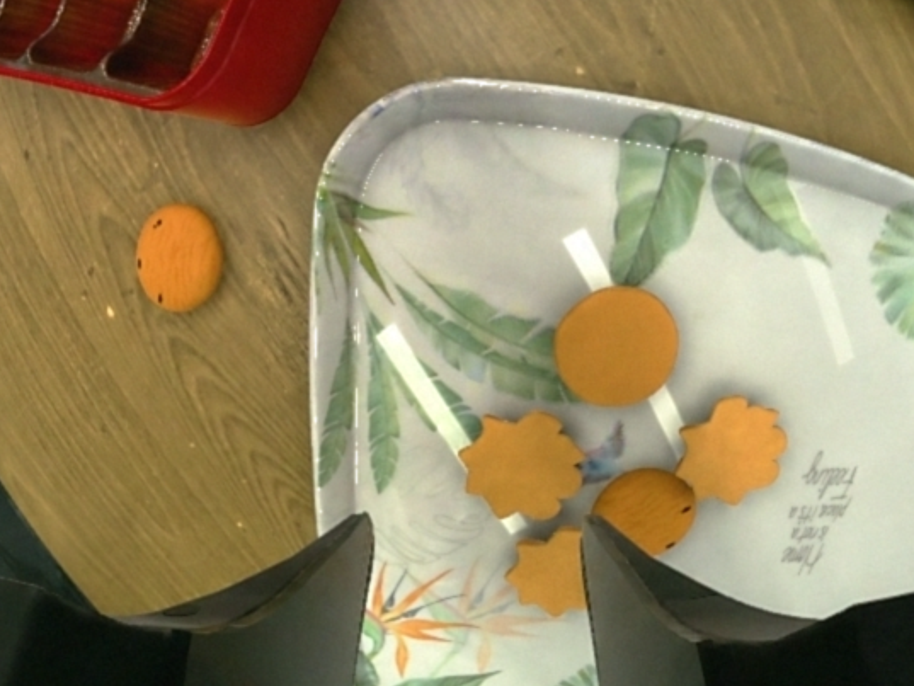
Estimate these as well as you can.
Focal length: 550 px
In the pointing direction, the distance still to close between the jaws and the smooth round cookie at (623, 336) is 0.06 metres.
The surface at (380, 11) lies ahead of the gripper tips, along the gripper axis, by 0.13 metres.
The horizontal offset in the image from the tool tip to the orange round cookie at (182, 251) is 0.11 metres left.
Looking down the gripper's axis, the fingertips are behind the surface at (182, 416) by 0.07 metres.
To line the gripper up with the smooth round cookie at (623, 336), it needs to move 0.05 metres right.
To center on the surface at (182, 416), the arm must translate left.
